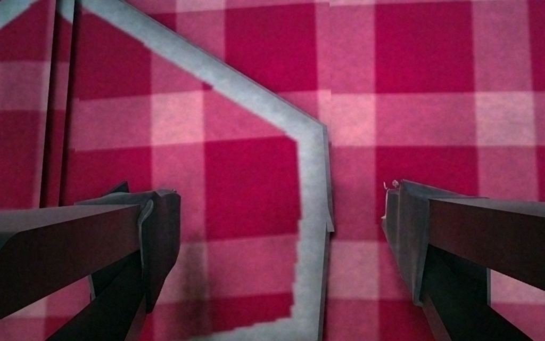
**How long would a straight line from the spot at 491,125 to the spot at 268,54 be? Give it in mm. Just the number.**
63

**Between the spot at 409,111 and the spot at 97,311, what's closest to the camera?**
spot at 97,311

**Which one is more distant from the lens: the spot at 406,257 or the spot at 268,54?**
spot at 268,54

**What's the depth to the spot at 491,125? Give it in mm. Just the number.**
145

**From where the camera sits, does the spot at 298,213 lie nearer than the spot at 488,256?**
No

